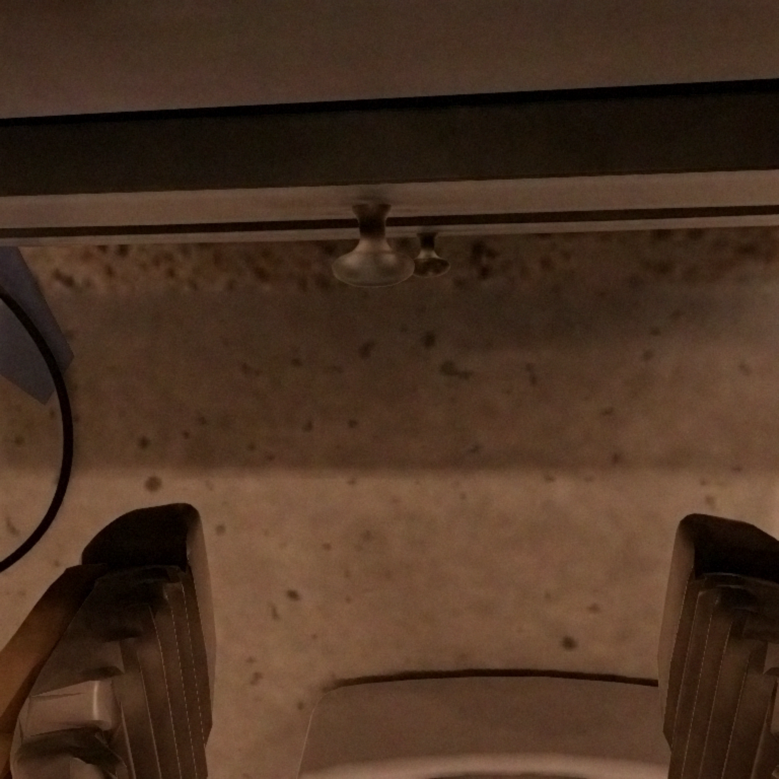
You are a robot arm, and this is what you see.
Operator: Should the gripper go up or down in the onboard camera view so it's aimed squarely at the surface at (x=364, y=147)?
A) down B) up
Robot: B
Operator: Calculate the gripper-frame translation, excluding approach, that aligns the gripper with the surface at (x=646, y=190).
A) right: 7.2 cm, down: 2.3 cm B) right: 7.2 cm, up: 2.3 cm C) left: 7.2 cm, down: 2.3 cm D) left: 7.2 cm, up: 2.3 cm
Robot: B
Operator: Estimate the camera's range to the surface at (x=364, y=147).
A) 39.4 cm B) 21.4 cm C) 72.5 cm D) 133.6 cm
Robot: B
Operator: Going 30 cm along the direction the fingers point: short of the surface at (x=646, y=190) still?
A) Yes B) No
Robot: B
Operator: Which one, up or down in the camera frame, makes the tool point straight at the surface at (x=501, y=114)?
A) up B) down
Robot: A
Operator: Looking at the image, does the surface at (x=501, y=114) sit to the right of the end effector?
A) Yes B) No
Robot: A
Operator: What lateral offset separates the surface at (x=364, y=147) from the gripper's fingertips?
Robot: Left: 1.3 cm.
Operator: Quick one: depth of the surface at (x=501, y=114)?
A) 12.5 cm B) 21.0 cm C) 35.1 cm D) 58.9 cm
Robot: B
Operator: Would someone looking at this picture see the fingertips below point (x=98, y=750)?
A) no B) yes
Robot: A
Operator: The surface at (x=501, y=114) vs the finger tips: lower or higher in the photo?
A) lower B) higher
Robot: B
